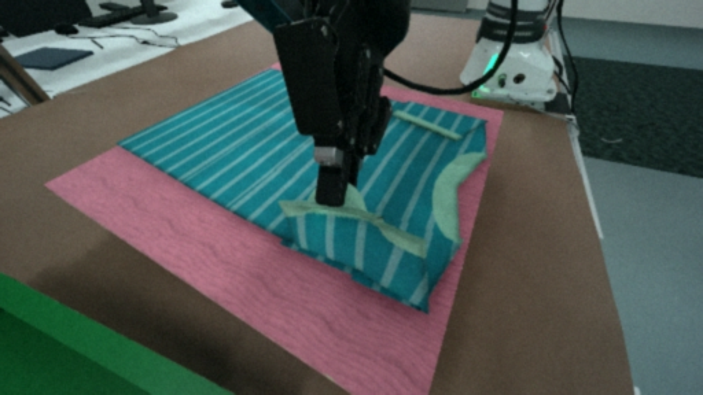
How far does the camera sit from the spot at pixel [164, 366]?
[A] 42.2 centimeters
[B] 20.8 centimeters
[B]
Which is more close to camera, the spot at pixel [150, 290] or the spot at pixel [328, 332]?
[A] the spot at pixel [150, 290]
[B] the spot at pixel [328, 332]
[B]
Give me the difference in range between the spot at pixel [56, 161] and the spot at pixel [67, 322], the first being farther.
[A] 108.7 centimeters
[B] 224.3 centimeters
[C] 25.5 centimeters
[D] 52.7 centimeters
[C]
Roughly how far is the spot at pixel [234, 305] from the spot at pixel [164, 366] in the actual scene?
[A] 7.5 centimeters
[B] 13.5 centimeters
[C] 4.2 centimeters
[A]
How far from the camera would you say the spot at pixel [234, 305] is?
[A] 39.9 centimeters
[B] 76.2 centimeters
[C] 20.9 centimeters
[C]
